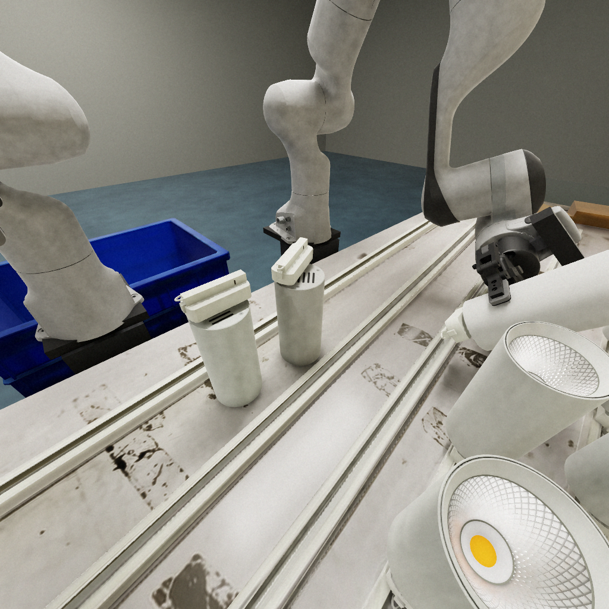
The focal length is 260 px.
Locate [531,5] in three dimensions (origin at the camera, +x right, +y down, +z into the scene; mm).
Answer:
(287, -378, 332)

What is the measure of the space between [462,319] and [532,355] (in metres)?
0.133

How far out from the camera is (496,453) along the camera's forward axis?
0.268 metres

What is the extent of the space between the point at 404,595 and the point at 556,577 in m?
0.137

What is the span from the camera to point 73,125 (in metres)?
0.369

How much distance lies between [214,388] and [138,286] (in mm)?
463

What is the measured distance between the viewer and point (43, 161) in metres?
0.377

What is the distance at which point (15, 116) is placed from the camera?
327 mm

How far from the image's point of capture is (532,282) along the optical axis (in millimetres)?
312

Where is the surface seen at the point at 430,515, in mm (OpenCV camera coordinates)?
(68, 114, 142)

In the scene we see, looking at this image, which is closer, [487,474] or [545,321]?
[487,474]

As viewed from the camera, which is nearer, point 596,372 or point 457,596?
point 457,596

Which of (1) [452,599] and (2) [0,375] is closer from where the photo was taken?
(1) [452,599]

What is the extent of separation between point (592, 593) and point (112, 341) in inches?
25.74

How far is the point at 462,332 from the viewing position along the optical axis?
363 mm

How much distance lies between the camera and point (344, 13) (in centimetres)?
46.8

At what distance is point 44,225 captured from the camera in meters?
0.390
